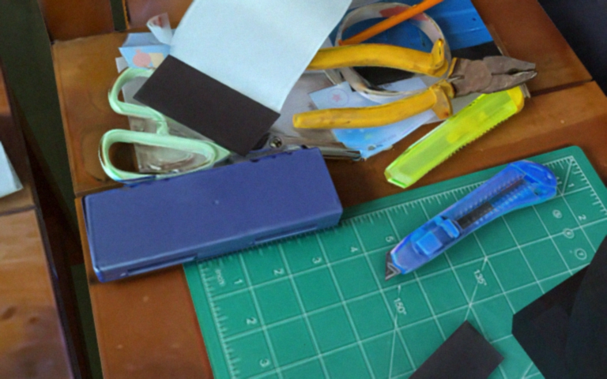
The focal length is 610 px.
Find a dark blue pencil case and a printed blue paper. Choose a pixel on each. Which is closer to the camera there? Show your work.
Dark blue pencil case: at (299, 189), depth ≈ 38.0 cm
Printed blue paper: at (132, 47), depth ≈ 42.3 cm
Compare the depths: 38.0 < 42.3
Closer to the camera: dark blue pencil case
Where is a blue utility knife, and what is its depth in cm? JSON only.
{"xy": [502, 192], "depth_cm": 41.7}
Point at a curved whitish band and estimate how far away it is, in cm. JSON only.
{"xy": [363, 88], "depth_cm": 43.3}
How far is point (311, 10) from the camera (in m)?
0.401
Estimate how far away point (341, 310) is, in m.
0.368
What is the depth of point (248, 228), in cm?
36.3
